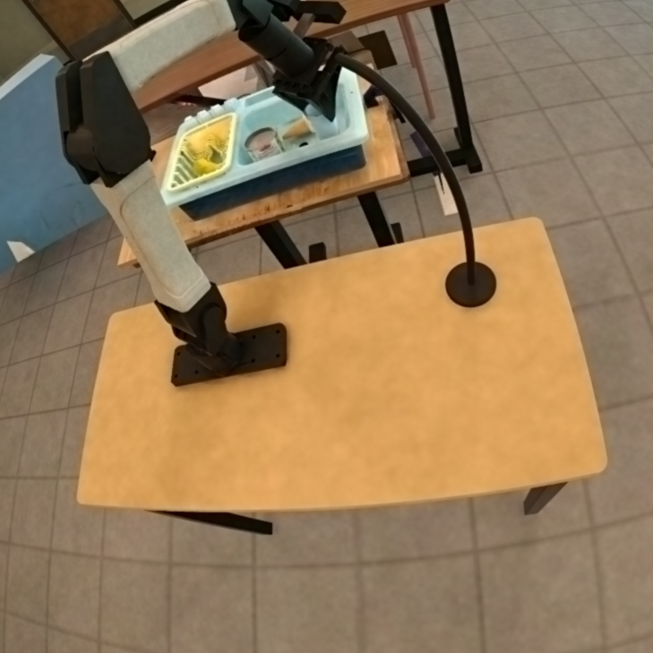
### Point (310, 111) and the yellow dish rack near (210, 135): which of them is farther from the lens?
yellow dish rack near (210, 135)

### i need the depth for point (129, 387)
(Unit: millimeters) Just the number.
755

### closer one? point (575, 382) / point (99, 140)
point (99, 140)

### How far back from the lens is point (256, 293), in millimeters? Just the number.
752

